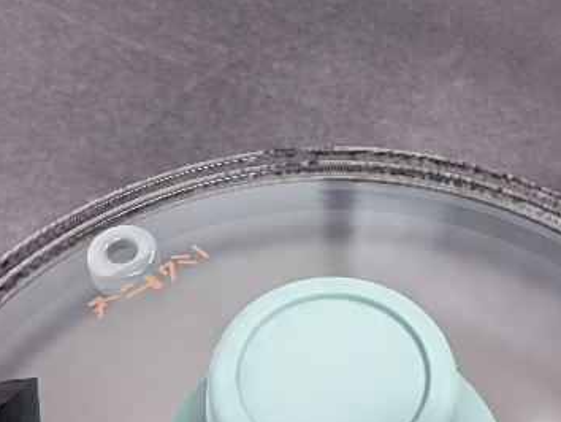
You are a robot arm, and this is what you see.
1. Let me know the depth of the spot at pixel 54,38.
38.6 centimeters or so.
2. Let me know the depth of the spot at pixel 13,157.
34.9 centimeters or so.
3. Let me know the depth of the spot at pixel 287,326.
14.0 centimeters or so.
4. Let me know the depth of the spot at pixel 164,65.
37.5 centimeters or so.
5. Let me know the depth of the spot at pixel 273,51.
37.8 centimeters or so.
